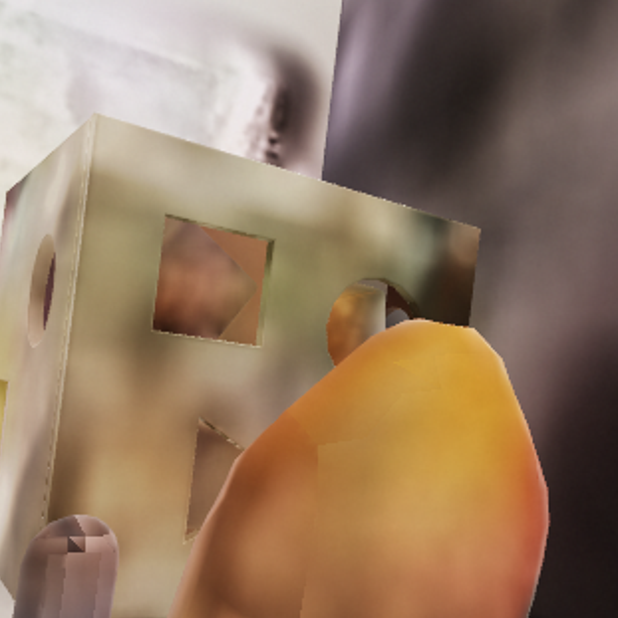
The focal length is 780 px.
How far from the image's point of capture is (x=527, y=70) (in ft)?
0.975

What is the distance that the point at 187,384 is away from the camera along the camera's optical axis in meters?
0.236

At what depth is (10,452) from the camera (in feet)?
0.887

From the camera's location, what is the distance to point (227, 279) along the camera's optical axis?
260 millimetres

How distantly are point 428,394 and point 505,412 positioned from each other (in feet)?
0.047

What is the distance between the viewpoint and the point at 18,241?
308 millimetres

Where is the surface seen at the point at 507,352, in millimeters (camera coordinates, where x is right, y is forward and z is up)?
(72, 276, -16)

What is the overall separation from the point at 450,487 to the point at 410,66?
34.8 cm

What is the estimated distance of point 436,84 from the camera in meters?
0.381

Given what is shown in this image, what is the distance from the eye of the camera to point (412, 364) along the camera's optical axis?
114 mm

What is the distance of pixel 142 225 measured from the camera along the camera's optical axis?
232 millimetres

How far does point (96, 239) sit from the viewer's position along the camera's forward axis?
226 mm

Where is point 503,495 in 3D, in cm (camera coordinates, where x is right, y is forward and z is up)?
(2.9, 11.0, -2.7)

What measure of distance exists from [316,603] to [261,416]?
5.89 inches

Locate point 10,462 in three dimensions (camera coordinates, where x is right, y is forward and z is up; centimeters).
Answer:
(-9.8, 26.8, -5.2)
